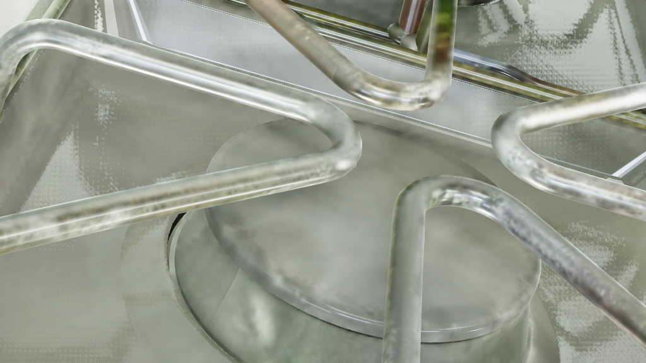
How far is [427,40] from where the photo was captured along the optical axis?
419 mm

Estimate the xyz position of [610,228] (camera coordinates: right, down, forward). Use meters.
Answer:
(0.090, 0.015, 0.415)

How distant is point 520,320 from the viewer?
323 millimetres

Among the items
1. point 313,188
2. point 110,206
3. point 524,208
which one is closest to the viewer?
point 110,206

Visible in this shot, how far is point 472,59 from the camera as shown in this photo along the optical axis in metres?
0.431

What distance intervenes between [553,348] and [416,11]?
0.128 meters

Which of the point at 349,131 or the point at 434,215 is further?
the point at 434,215

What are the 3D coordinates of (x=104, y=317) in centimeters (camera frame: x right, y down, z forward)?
(-5.3, 3.3, 31.8)

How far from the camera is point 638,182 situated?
0.432 metres

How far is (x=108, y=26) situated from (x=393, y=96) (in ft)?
0.416

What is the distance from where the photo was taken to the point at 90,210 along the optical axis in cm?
25.8

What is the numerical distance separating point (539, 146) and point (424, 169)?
93 mm

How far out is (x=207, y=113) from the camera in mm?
408

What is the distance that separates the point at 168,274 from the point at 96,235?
1.15 inches

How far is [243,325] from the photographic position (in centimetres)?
30.7

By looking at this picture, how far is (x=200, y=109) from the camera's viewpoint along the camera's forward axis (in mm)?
409

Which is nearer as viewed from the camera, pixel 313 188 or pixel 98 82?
pixel 313 188
